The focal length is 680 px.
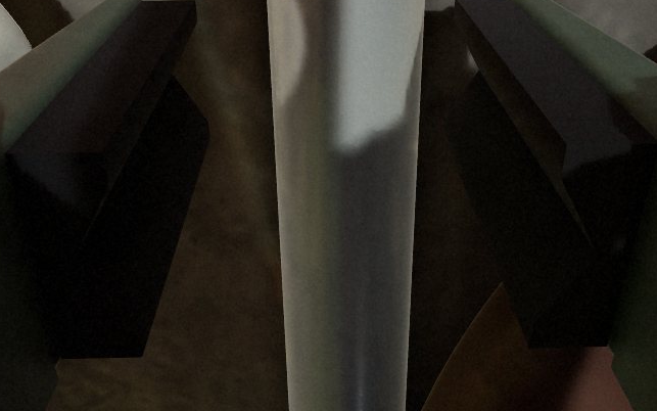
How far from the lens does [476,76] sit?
0.333 ft

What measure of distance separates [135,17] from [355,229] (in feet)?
0.172

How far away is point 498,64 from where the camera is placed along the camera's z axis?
7.4 centimetres

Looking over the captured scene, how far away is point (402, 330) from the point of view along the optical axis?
5.42 inches

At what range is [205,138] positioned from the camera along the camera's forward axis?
102mm

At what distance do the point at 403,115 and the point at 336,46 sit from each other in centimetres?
1.7

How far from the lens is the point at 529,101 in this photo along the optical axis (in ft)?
0.207

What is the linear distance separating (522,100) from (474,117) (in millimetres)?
30

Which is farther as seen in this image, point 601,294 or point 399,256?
point 399,256

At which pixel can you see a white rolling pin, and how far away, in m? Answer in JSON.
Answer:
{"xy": [358, 225], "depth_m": 0.120}

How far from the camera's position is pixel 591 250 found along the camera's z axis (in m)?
0.060

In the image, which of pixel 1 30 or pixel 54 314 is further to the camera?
pixel 1 30

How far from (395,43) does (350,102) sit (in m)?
0.012

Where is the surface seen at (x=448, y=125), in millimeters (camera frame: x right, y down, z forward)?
(18, -12, 103)

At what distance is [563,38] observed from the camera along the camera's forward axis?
77 mm

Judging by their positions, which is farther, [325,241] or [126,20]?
[325,241]

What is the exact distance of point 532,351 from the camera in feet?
0.350

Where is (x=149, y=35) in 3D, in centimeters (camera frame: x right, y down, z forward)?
(-2.1, -2.0, 8.1)
